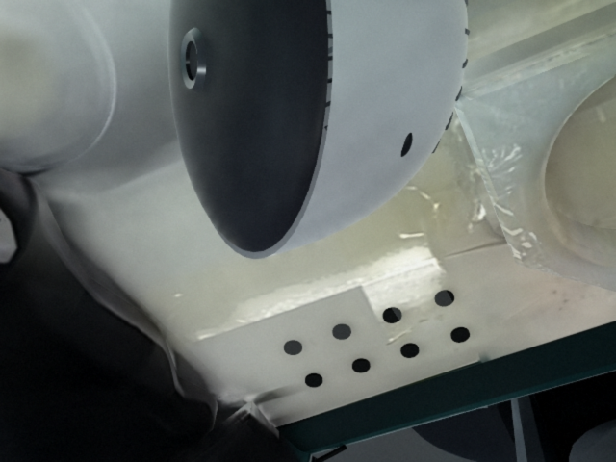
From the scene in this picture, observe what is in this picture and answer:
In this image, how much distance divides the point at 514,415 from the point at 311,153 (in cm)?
68.5

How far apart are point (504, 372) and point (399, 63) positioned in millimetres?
296

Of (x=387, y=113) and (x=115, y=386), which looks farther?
(x=115, y=386)

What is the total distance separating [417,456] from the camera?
5.581ft

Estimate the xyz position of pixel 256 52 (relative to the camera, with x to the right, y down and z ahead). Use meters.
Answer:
(-0.012, -0.042, 0.167)

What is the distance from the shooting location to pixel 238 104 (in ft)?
0.58

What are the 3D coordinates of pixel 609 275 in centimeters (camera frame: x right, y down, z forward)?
(14.6, 2.2, 34.0)

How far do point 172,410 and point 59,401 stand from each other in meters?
0.07

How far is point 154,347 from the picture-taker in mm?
380

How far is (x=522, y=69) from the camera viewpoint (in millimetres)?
279

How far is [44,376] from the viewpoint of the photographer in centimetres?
34.4

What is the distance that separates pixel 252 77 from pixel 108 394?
248 mm

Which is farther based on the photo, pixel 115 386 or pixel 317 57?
pixel 115 386

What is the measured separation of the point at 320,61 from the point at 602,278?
241mm

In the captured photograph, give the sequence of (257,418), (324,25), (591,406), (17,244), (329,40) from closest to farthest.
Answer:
1. (324,25)
2. (329,40)
3. (17,244)
4. (257,418)
5. (591,406)

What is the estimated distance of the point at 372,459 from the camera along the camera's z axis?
5.593 feet

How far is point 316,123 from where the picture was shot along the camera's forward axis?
16.0 cm

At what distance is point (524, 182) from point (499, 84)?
49 mm

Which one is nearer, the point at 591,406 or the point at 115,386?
the point at 115,386

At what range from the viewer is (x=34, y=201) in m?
0.32

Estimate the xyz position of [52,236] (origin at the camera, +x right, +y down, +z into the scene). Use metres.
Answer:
(-0.122, 0.003, 0.334)

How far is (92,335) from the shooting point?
353mm

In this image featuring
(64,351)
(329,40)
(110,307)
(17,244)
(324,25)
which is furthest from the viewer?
(110,307)
